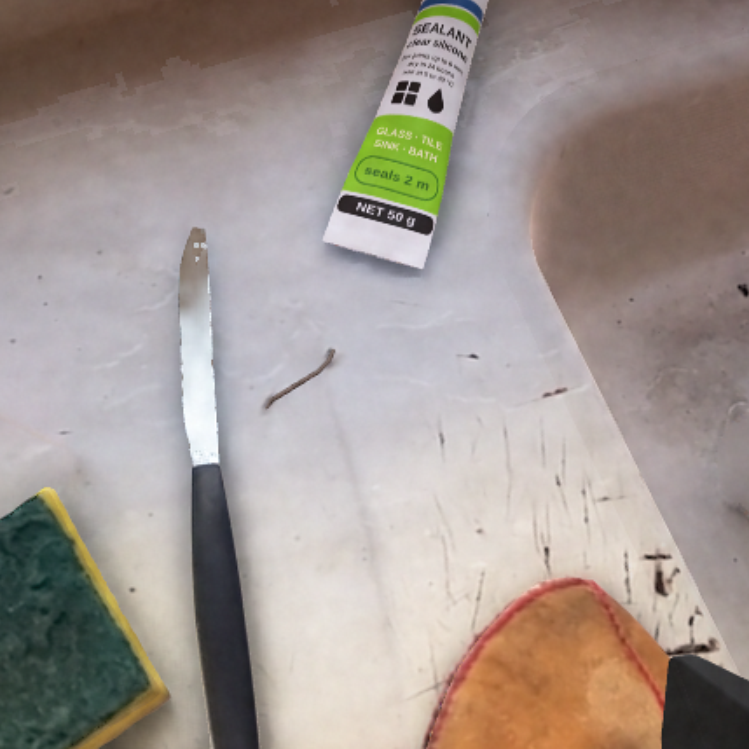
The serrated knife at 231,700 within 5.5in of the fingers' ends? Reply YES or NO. NO
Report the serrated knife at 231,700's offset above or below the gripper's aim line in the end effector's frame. down by 4.7in
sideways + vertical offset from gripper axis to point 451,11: right by 3.2in, then up by 2.5in
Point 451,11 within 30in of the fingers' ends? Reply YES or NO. YES
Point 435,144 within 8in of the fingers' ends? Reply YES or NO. NO
